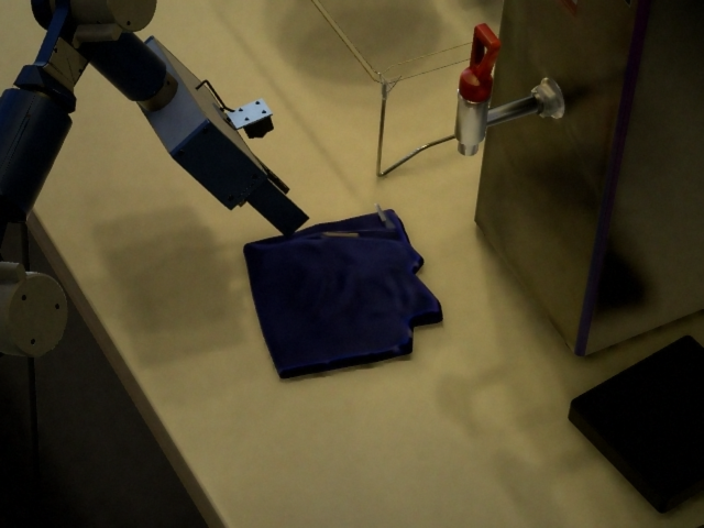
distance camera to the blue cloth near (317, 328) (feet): 7.7
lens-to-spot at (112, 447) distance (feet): 8.5
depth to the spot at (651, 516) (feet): 7.4
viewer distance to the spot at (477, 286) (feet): 7.9
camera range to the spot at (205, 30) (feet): 8.5
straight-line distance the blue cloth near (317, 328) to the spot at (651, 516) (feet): 1.1
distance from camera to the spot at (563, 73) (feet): 7.2
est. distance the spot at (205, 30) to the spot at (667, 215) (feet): 1.9
